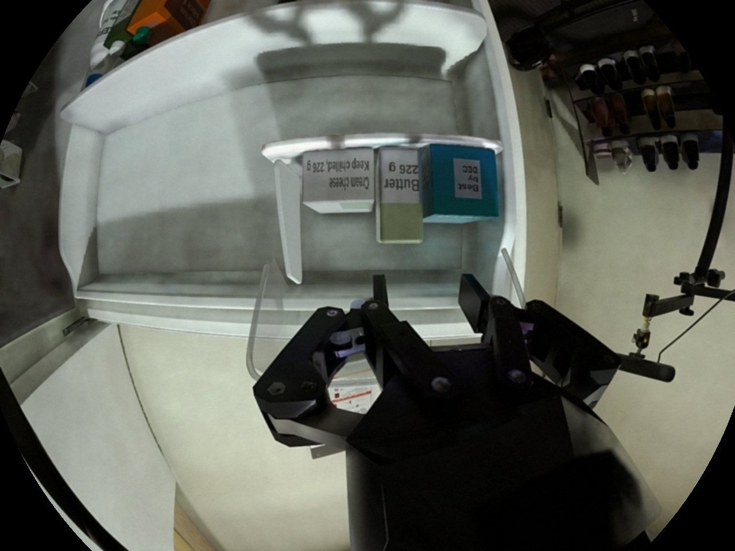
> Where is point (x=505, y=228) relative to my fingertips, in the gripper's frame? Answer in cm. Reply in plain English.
In the end effector's own frame, reaching point (x=505, y=228) takes a move of 9 centimetres right, 2 centimetres up and 7 centimetres forward.
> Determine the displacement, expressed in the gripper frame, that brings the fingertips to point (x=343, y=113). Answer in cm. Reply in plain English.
To get to point (x=343, y=113): 7 centimetres left, 14 centimetres up and 18 centimetres forward.
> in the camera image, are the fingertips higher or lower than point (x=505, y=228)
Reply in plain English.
In the camera image, the fingertips appear lower than point (x=505, y=228).
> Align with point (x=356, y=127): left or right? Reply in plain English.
I'm going with left.
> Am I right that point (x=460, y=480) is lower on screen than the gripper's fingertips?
Yes.
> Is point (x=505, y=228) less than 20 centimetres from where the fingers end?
Yes.
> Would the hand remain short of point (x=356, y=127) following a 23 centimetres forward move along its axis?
No.
